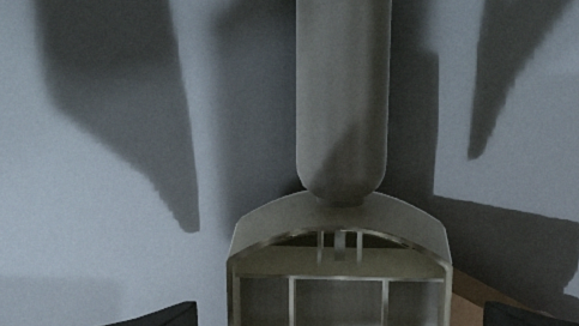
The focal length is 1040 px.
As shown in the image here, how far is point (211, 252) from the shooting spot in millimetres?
242

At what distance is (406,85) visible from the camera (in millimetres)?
230

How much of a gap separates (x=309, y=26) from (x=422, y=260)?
57mm

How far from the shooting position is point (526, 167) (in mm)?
249

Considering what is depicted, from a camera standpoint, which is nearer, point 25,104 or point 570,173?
point 25,104

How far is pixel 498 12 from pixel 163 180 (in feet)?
0.27

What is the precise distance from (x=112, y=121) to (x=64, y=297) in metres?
0.05

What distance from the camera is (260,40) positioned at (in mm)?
217

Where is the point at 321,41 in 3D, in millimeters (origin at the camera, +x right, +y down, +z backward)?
(6, -23, -199)

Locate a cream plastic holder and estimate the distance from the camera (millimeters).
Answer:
(359, 288), 226 millimeters

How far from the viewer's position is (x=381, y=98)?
0.21m

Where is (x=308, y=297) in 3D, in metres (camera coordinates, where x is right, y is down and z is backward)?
(0.004, 0.029, -0.227)

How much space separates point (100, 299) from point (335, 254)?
0.06 metres

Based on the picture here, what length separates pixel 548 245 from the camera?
264 millimetres

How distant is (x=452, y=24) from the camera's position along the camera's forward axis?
0.22 meters

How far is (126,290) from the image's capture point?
0.797ft

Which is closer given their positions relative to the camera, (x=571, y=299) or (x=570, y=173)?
(x=570, y=173)

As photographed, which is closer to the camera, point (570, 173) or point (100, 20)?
point (100, 20)
